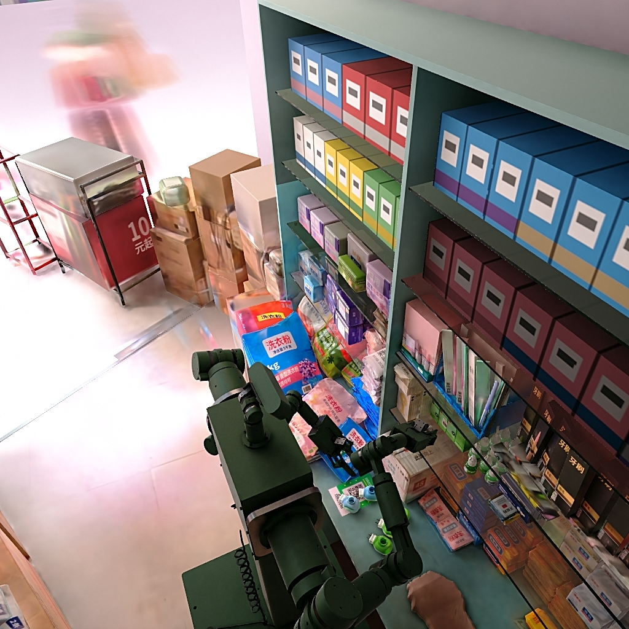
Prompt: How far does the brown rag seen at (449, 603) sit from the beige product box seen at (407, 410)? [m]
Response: distance from the beige product box seen at (407, 410) to the brown rag seen at (449, 603) is roughly 0.61m

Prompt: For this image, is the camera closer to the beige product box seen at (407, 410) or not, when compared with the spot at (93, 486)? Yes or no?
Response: yes

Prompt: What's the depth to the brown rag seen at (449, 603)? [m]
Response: From the viewpoint of this photo, the brown rag seen at (449, 603) is 1.58m away.

